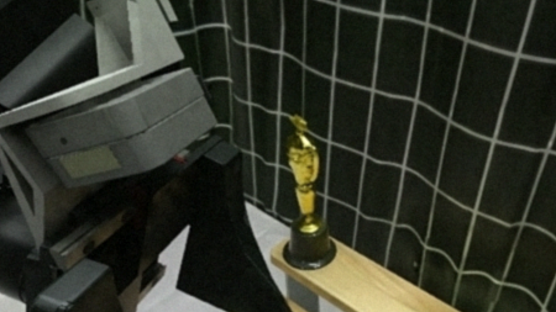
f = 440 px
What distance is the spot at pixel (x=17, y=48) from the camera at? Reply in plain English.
I'd say 24.8cm.
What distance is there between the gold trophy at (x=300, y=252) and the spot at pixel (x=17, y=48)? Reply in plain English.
That's roughly 24.5cm.
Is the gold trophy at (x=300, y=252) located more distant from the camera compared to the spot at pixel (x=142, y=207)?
Yes
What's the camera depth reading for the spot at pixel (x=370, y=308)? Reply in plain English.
Its depth is about 35.0cm.
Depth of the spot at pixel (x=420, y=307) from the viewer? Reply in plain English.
About 34.4cm from the camera.
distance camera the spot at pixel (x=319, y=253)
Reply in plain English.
39.7cm.
